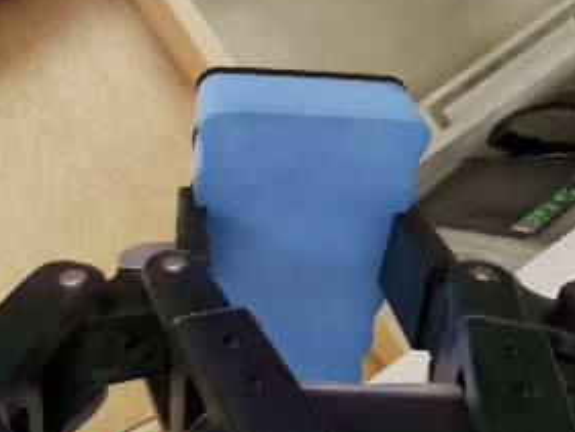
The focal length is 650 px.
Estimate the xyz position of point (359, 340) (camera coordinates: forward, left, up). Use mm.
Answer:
(183, -18, -33)

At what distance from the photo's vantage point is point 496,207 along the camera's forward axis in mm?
513

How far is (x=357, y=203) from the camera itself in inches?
6.10

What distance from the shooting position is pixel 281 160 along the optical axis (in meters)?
0.145

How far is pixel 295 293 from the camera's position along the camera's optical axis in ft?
0.558

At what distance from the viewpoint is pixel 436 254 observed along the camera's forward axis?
0.141 metres

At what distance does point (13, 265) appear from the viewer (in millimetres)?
395

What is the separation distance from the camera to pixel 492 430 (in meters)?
0.086

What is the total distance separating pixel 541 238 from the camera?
42.6 centimetres

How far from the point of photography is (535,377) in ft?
0.317

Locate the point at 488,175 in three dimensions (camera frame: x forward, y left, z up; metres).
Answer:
(0.590, -0.168, 0.038)

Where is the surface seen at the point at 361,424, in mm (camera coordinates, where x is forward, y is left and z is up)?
(93, -9, -28)
